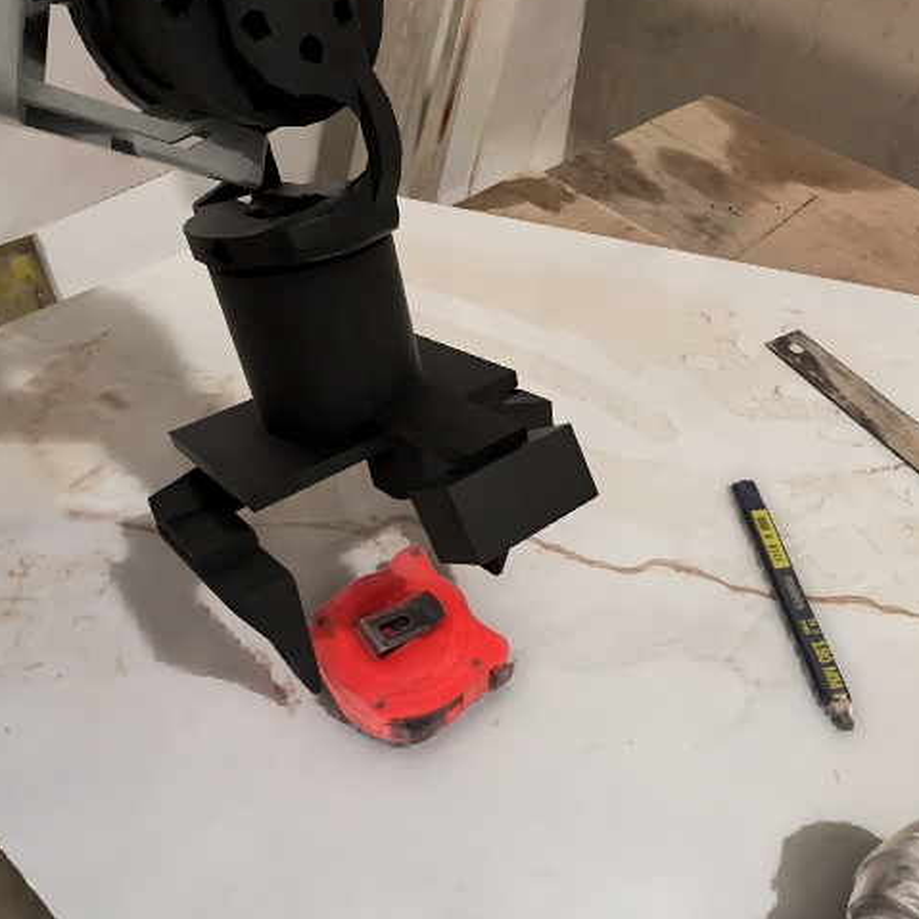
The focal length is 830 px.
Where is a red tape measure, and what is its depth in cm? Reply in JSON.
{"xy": [388, 620], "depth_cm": 33.9}
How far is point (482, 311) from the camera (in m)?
0.543
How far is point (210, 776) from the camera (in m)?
0.332
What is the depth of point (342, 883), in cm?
31.3
